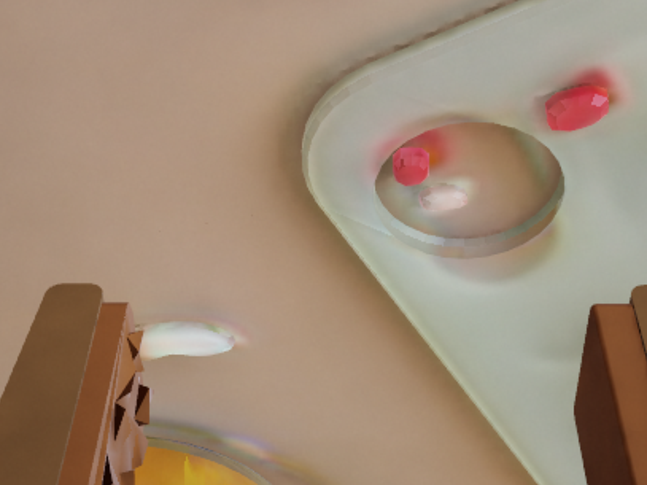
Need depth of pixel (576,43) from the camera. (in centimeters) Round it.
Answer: 18
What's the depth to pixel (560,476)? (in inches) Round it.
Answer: 10
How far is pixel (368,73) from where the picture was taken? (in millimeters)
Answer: 183
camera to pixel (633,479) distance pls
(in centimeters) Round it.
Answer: 8
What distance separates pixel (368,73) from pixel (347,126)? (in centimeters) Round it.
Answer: 1
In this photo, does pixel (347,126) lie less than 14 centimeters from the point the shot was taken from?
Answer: No.
